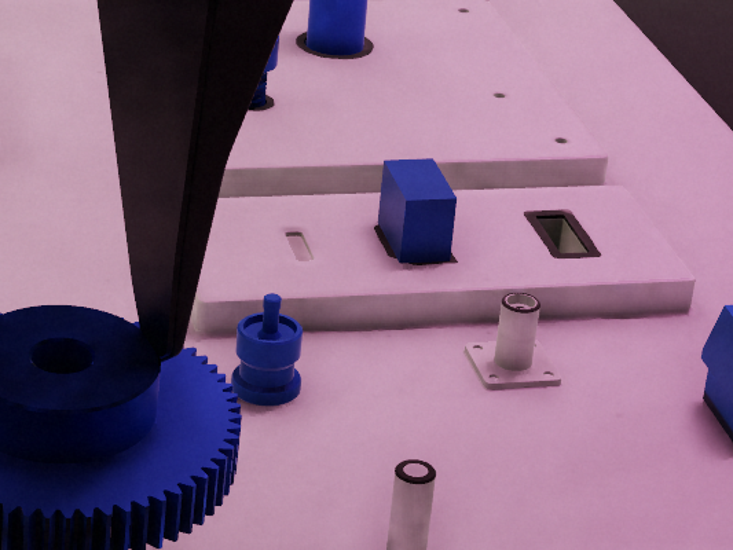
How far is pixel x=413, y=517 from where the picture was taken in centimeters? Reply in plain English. The camera depth at pixel x=413, y=517 is 39.8 centimeters.
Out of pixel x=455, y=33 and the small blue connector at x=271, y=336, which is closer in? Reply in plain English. Of pixel x=455, y=33 and the small blue connector at x=271, y=336, the one in front from the camera's view is the small blue connector at x=271, y=336.
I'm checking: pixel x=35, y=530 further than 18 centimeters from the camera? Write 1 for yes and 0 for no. 1
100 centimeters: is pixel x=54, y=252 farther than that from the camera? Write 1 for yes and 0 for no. 0
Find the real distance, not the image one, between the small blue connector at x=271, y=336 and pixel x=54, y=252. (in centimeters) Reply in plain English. Taking depth into account, the small blue connector at x=271, y=336 and pixel x=54, y=252 are 7.7 centimeters apart.
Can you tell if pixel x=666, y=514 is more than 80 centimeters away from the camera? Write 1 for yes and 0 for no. 0
